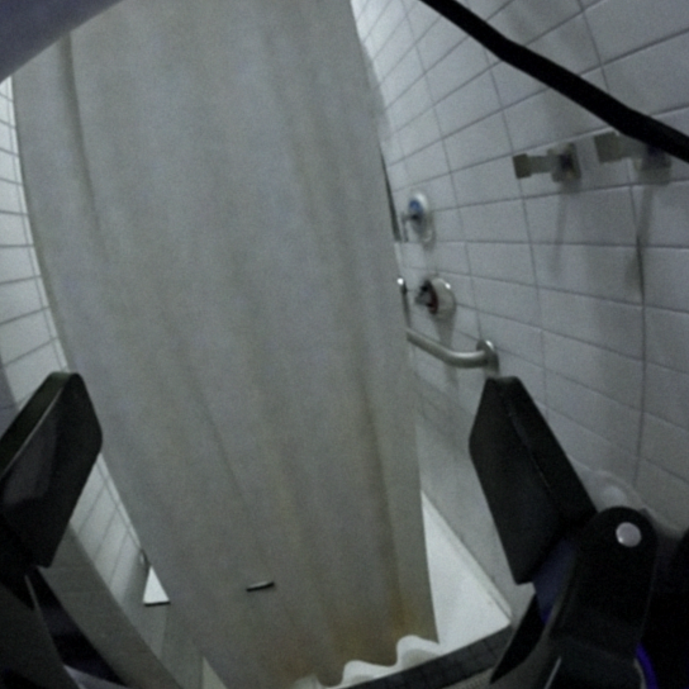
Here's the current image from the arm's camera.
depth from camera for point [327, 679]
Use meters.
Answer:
The z-distance from the camera to point [327, 679] is 0.895 meters.
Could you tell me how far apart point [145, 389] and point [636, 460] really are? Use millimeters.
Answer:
The estimated distance from point [636, 460] to point [145, 389] is 790 millimeters.
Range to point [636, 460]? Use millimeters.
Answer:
The range from the camera to point [636, 460] is 512 millimeters.
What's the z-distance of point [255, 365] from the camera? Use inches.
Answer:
Seen from the camera, point [255, 365] lies at a depth of 29.5 inches.
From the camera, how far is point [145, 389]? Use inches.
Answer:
In this image, the depth of point [145, 389] is roughly 26.7 inches.
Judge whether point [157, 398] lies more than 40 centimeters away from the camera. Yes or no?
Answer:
yes
